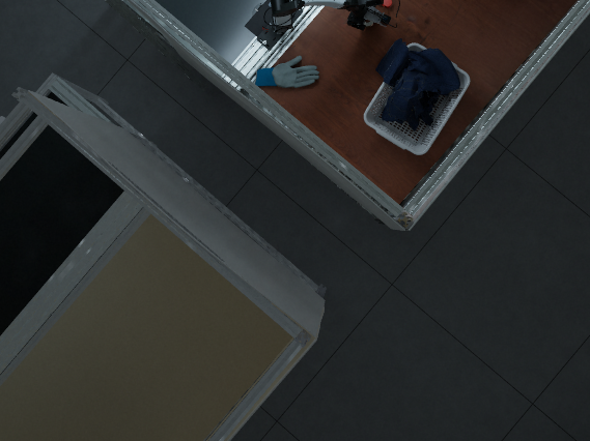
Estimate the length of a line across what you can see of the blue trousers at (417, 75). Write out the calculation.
Real span ~ 28.1 cm
Opposite edges: (402, 123), (427, 48)
Span in the image = sqrt((427 - 402)**2 + (123 - 48)**2) = 79 px
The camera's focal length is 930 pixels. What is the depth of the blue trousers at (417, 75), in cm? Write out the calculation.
Distance = focal length * real span / span in the image = 930 * 28.1 / 79 = 330.8 cm
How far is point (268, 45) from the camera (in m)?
3.514
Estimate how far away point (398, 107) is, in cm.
334.0
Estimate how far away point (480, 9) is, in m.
3.476
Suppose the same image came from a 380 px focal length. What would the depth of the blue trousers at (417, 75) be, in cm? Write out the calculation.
Distance = focal length * real span / span in the image = 380 * 28.1 / 79 = 135.2 cm
